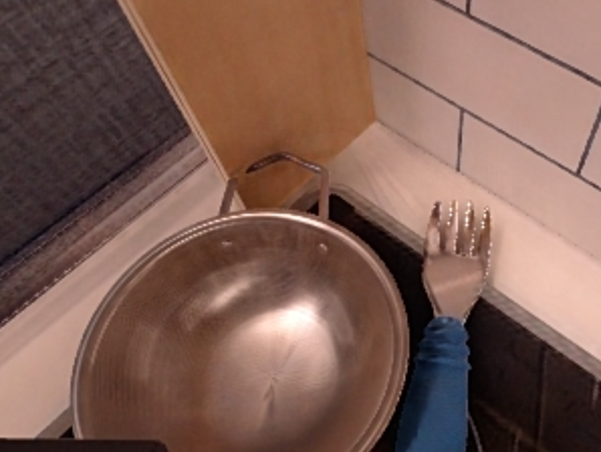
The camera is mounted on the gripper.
(1) Estimate the camera's range to the spot at (196,182). Write numbers in words.
Solution: twenty-five centimetres
(2) How far away from the viewer does the wok near (285,360) sit? Write numbers in words.
Solution: nineteen centimetres
(3) The spot at (372,231) and the spot at (105,134): which is further from the camera?
Solution: the spot at (105,134)
(4) Roughly how far is the spot at (196,182) from the wok near (285,360) in the actual scene? Write numbers in words.
Solution: nine centimetres
(5) Estimate the distance between the camera and the spot at (200,358). Write numbers in words.
Solution: nineteen centimetres
(6) What's the depth to the spot at (259,398)? Write numbers in words.
Solution: eighteen centimetres
(7) Which one's nearer, the spot at (53,400) or the spot at (593,128)?
Solution: the spot at (593,128)
